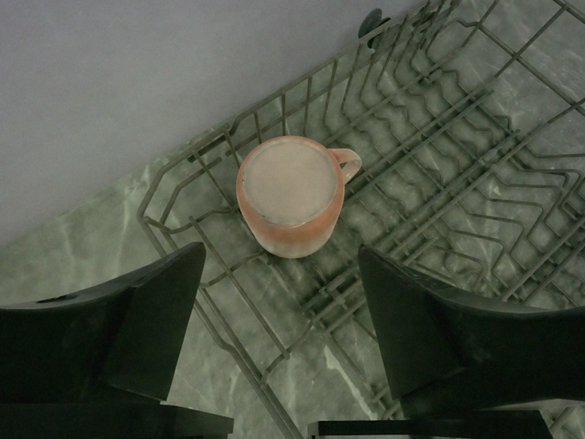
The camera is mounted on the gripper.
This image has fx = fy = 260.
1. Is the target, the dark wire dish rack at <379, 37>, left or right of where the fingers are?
right
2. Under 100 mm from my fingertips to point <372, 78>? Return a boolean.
false
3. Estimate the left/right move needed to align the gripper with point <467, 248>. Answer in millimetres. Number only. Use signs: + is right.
196
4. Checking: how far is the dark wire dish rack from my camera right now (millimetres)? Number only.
248
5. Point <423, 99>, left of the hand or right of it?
right
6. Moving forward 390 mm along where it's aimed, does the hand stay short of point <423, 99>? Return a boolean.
false
